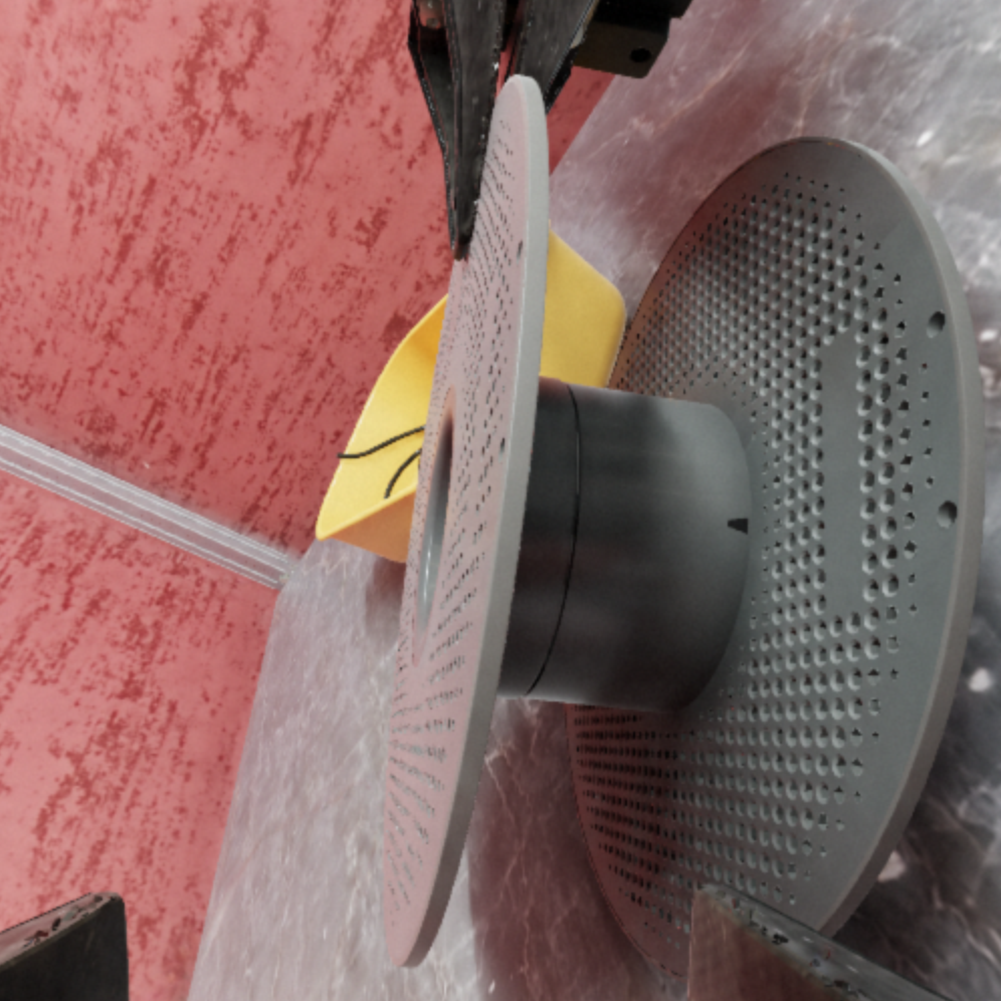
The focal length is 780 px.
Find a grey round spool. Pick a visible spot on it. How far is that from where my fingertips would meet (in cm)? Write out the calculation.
Where the fingertips would meet: pixel (408, 944), depth ≈ 8.5 cm
Grey round spool: pixel (794, 507), depth ≈ 14.9 cm
Forward = object depth - fingertip depth = 14.9 - 8.5 = 6.4 cm
Right of the fingertips ≈ 7.1 cm
Down from the fingertips ≈ -5.2 cm
Total distance = sqrt(forward^2 + right^2 + down^2) = sqrt(6.4^2 + 7.1^2 + (-5.2)^2) = 10.9 cm
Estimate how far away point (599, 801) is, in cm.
23.6
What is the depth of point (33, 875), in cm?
56.2
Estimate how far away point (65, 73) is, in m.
0.665
